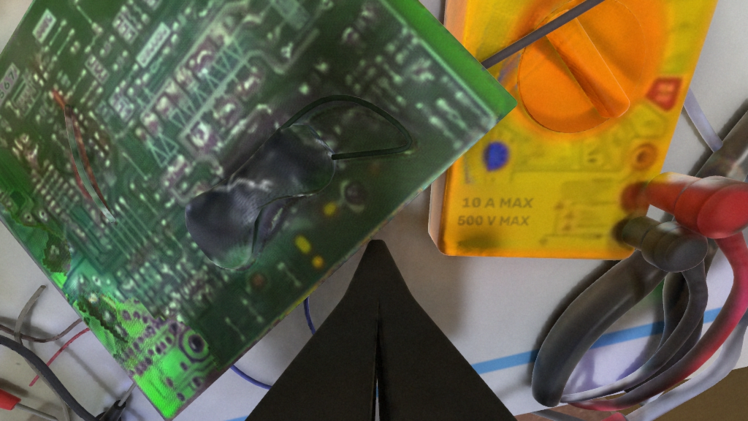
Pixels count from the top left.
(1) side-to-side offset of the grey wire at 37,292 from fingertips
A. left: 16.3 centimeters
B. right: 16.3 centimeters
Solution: A
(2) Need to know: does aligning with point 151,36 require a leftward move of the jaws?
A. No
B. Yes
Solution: B
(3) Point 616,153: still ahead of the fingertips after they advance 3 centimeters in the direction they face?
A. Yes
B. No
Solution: B
